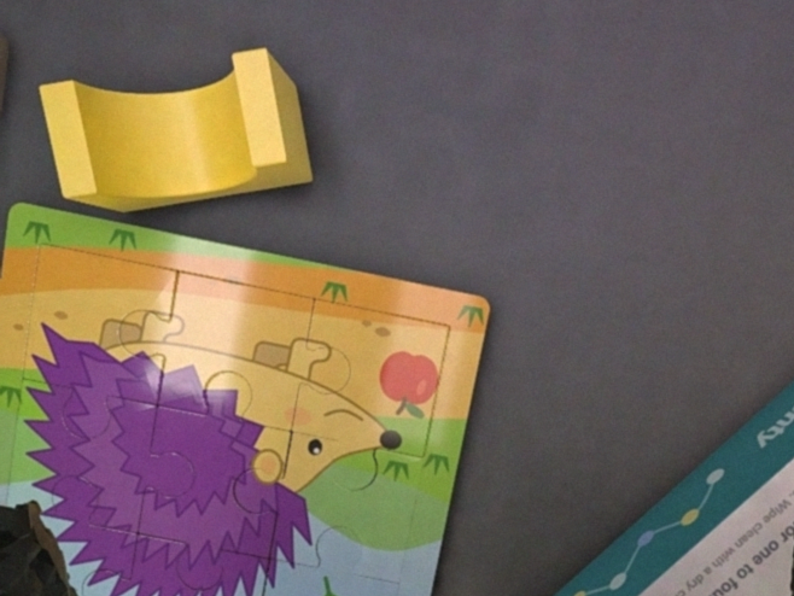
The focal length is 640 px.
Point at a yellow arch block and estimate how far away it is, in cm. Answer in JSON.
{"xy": [268, 146], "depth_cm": 16.0}
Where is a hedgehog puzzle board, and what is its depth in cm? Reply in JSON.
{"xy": [39, 225], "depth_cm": 18.5}
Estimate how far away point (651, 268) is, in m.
0.192
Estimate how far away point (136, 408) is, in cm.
19.1
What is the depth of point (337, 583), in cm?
19.7
